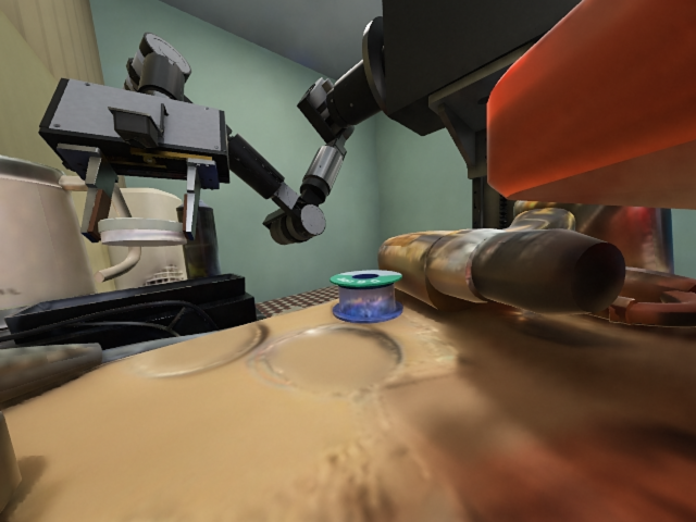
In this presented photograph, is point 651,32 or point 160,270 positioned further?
point 160,270

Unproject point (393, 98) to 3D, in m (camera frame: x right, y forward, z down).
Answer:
(0.094, 0.446, -0.337)

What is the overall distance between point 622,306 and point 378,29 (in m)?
0.644

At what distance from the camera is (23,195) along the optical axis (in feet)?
0.996

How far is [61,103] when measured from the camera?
0.201 metres

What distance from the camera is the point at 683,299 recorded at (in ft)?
0.379

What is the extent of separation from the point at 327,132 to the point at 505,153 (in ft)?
2.352

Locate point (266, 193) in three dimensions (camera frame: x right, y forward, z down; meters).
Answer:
(-0.164, 0.435, -0.137)

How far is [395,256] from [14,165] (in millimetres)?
532

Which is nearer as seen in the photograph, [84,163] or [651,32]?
[651,32]

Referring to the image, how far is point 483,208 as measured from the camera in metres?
0.597

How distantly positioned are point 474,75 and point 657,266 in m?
0.354

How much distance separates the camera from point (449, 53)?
1.192ft

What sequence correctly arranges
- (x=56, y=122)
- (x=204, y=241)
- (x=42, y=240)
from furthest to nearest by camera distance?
1. (x=204, y=241)
2. (x=42, y=240)
3. (x=56, y=122)

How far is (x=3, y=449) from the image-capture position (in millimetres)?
52

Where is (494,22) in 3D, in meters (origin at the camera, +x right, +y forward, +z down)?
(0.216, 0.318, -0.353)

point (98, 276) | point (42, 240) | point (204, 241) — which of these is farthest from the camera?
point (204, 241)

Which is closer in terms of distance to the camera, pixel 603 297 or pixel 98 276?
pixel 603 297

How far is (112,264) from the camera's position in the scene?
1117mm

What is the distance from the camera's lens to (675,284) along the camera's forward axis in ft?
0.407

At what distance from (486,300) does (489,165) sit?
8.2 cm

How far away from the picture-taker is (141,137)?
0.194m

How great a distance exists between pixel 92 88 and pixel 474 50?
501 mm
